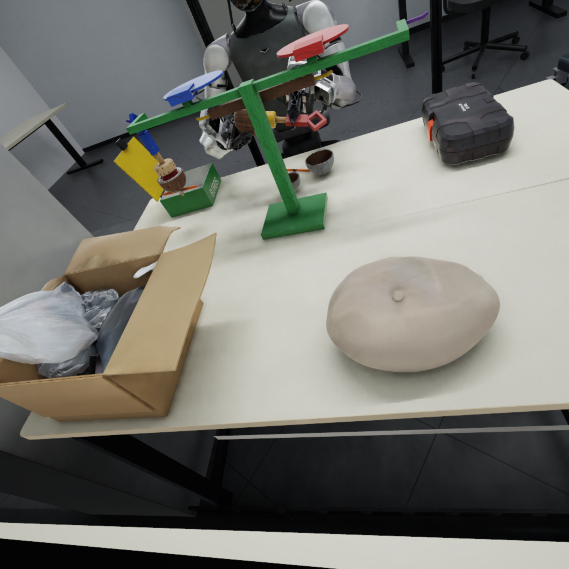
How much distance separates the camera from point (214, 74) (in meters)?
0.673

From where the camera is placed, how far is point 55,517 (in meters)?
1.351

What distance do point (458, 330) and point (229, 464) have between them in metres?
1.129

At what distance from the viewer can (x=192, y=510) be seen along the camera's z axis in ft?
3.790

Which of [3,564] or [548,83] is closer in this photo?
[548,83]

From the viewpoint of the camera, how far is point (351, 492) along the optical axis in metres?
1.069

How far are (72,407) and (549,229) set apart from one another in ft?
2.740

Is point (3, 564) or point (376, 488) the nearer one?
point (376, 488)

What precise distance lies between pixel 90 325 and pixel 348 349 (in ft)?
1.473

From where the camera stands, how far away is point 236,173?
108.7 centimetres

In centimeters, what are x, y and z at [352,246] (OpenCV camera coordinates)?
(13.7, -7.7, 68.1)

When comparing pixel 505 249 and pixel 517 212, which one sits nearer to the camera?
pixel 505 249

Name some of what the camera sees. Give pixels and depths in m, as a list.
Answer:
- large grey bowl (320, 161): 0.919 m
- milky plastic bag (57, 323): 0.548 m
- red-handled rod (306, 119): 0.768 m
- dark grey case (452, 119): 0.741 m
- crumpled plastic film (105, 302): 0.634 m
- stand (290, 220): 0.785 m

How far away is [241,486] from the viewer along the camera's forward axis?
1.192 meters

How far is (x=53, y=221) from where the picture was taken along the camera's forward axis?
85.4cm

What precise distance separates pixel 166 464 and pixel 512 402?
83.8 cm

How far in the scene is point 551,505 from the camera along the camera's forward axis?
0.899 meters

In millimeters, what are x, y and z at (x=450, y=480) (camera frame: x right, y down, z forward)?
(498, 587, 1005)
